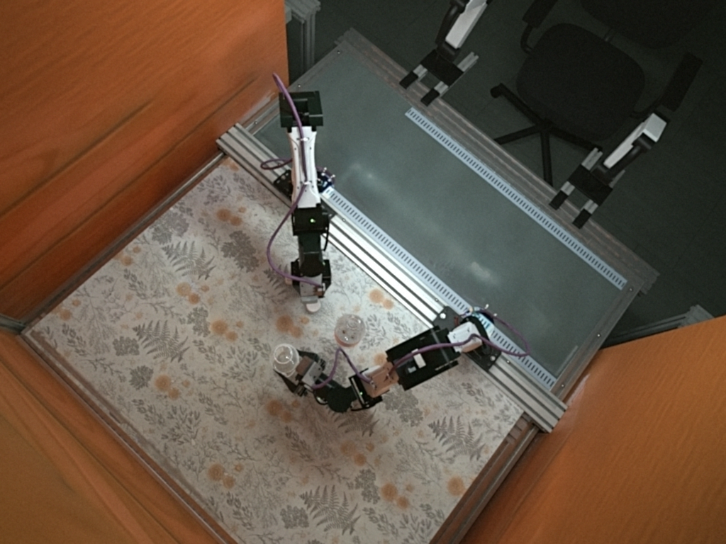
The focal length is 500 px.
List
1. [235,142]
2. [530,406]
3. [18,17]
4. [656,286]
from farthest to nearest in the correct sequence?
[656,286] > [235,142] > [530,406] > [18,17]

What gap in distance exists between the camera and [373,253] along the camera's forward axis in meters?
1.42

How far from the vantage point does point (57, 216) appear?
1.16m

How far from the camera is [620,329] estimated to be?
2.26 metres

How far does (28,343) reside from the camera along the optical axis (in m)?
1.28

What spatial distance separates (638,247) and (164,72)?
220.6 centimetres

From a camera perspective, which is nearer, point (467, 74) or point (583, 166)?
point (583, 166)

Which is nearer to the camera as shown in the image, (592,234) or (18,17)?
(18,17)

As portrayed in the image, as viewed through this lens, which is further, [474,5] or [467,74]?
[467,74]

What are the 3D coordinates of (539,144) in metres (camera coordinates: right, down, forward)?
(0.887, -0.645, 2.504)

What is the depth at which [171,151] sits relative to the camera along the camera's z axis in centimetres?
134.0

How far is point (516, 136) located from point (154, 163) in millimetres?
1699

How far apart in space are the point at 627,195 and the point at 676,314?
2.036 ft

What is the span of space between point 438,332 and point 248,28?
0.88 m

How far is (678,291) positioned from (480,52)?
1.55 meters

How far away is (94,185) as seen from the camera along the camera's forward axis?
118.9cm

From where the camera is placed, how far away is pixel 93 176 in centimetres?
116.2

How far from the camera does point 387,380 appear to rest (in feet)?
3.49

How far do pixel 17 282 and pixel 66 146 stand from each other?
15.95 inches

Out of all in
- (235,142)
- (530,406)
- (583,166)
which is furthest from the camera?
(583,166)

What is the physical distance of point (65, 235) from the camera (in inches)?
48.44

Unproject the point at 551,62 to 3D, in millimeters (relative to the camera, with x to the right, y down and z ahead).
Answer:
(778, -866, 2055)

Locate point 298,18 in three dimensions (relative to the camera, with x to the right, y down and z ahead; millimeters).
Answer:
(-215, -849, 1664)
